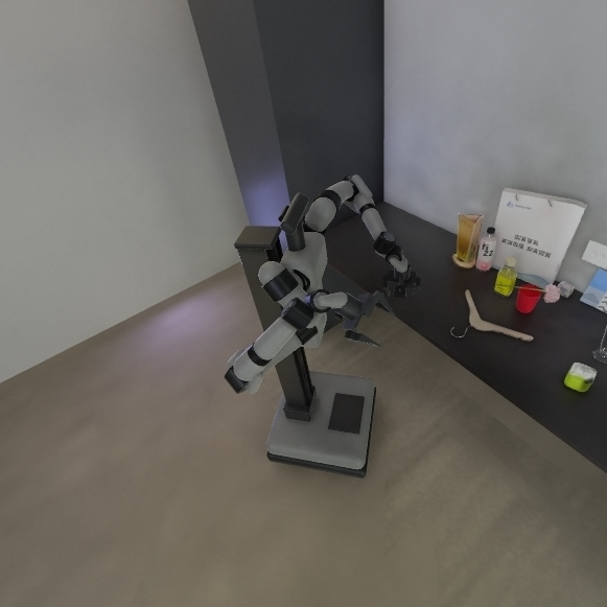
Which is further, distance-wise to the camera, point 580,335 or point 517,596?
point 517,596

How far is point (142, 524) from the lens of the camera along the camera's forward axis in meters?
1.780

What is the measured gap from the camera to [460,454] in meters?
1.792

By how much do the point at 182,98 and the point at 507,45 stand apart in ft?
6.117

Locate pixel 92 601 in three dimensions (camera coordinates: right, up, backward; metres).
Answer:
(-0.885, -1.248, -1.591)

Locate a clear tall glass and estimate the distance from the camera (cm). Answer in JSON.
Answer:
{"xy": [605, 350], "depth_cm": 118.6}

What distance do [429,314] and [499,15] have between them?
104.4 centimetres

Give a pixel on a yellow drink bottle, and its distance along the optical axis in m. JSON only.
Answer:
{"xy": [510, 275], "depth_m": 1.397}

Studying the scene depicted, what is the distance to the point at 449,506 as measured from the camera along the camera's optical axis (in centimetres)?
164.4

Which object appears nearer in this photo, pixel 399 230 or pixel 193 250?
pixel 399 230

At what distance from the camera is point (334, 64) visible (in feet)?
5.042

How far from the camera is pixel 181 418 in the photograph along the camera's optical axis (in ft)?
7.115

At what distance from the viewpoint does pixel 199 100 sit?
2377 mm

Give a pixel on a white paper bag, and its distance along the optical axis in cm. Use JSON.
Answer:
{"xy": [518, 225], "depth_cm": 141.9}

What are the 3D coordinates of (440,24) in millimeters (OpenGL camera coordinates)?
(518, 1056, -1374)

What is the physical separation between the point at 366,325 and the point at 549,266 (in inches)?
47.97

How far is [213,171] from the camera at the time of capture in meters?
2.675

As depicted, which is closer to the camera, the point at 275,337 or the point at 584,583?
the point at 275,337

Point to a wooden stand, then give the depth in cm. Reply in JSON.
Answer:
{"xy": [471, 227], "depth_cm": 151.8}

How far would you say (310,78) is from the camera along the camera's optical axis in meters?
1.510

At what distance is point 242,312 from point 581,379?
2.080 metres
